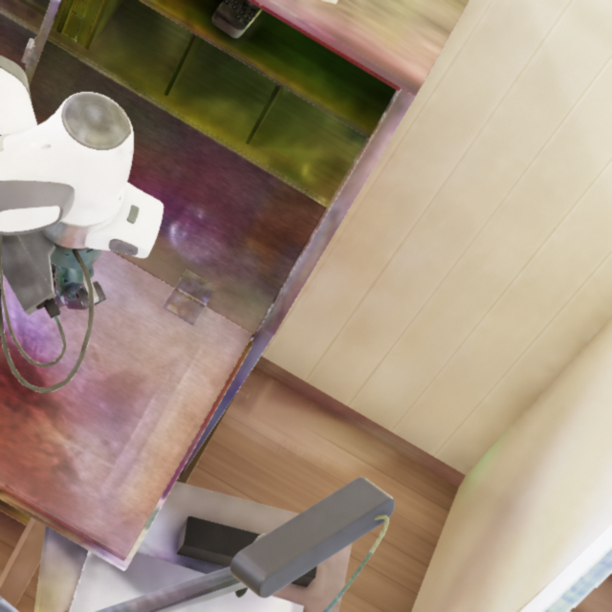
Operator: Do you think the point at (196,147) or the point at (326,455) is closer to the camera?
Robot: the point at (196,147)
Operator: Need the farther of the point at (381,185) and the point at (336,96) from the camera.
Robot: the point at (381,185)
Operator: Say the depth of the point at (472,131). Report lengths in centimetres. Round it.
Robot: around 264 cm
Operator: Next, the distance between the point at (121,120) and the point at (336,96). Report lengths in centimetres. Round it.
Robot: around 50 cm
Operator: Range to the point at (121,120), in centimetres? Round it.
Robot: around 188 cm
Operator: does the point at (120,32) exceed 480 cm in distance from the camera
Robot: no
